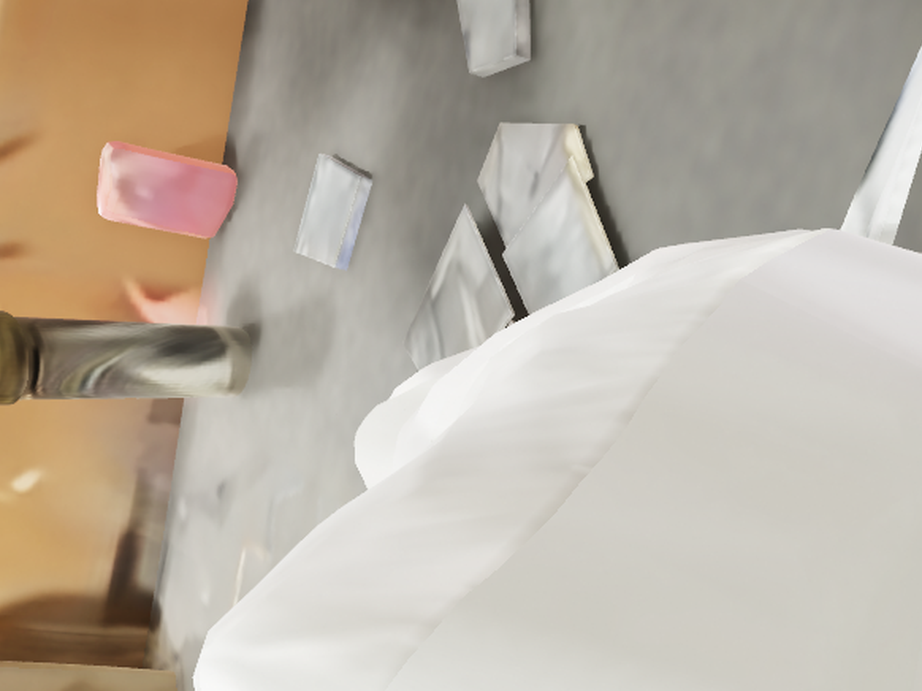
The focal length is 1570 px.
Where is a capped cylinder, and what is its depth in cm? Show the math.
Position in the image: (78, 362)
Opposite edges: (99, 320), (99, 399)
Apparent size = 399 - 320 = 79 px
Actual size ≈ 4.1 cm
Depth = focal length * actual size / apparent size = 1570 * 4.1 / 79 = 81.5 cm
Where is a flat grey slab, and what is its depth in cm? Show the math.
Position in the image: (330, 195)
Opposite edges: (318, 261), (346, 164)
Apparent size = sqrt((346 - 318)^2 + (261 - 164)^2) = 101 px
Actual size ≈ 5.0 cm
Depth = focal length * actual size / apparent size = 1570 * 5.0 / 101 = 77.7 cm
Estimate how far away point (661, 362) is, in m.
0.14
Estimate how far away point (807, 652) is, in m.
0.12
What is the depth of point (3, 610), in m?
0.93
